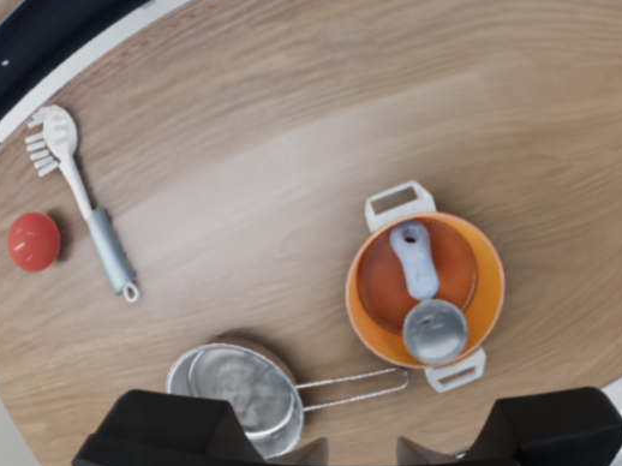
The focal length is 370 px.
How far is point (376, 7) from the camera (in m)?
0.194
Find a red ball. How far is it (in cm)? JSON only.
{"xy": [39, 243], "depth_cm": 18.8}
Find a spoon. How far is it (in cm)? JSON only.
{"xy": [434, 332], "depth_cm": 20.7}
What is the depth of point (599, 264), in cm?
22.4
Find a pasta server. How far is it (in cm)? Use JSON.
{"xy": [115, 267], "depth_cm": 21.4}
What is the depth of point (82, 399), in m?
0.248
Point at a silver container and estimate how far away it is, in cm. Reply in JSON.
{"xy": [233, 363], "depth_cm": 23.6}
